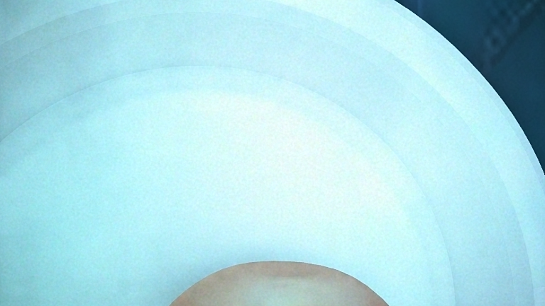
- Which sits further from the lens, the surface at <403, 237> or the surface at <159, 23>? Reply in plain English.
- The surface at <403, 237> is the farther one.
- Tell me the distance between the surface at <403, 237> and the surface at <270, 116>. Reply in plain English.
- roughly 54 mm
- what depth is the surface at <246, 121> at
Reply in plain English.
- The camera is 177 mm from the surface at <246, 121>.
